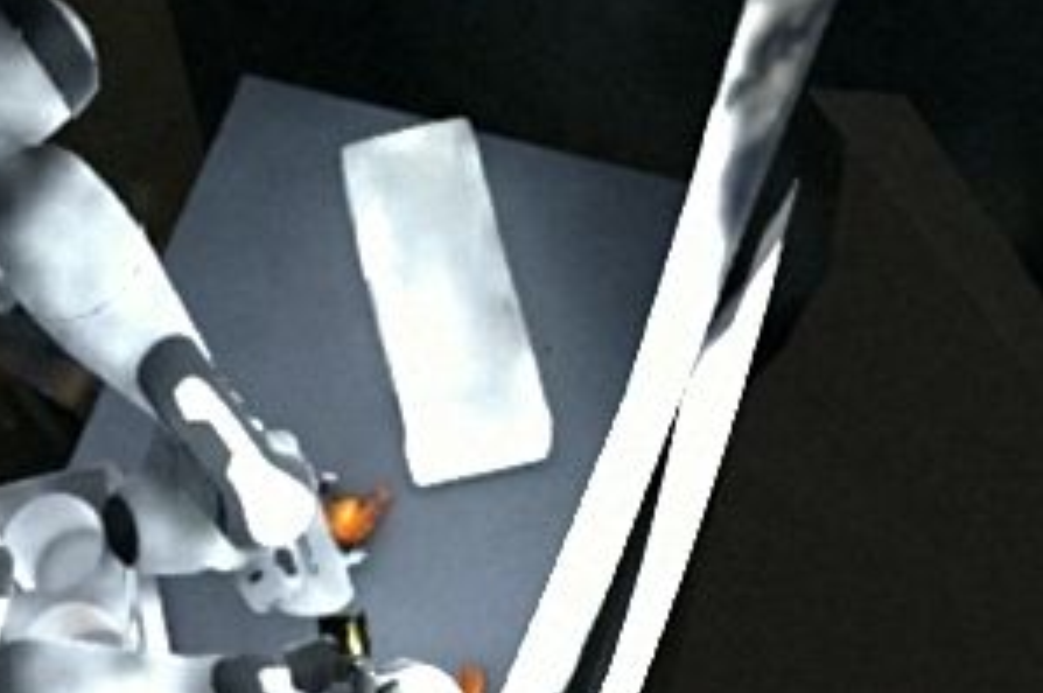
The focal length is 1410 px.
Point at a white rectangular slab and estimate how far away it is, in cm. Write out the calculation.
Pixel: (456, 292)
Endpoints: (402, 133), (487, 472)
Span in pixels = √((487 − 402)² + (472 − 133)²) = 349 px
True span ≈ 40.3 cm
Depth = focal length × true span ÷ span in pixels = 1410 × 40.3 ÷ 349 = 162.8 cm
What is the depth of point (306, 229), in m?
1.670
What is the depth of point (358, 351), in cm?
160.8
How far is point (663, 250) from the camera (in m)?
1.607
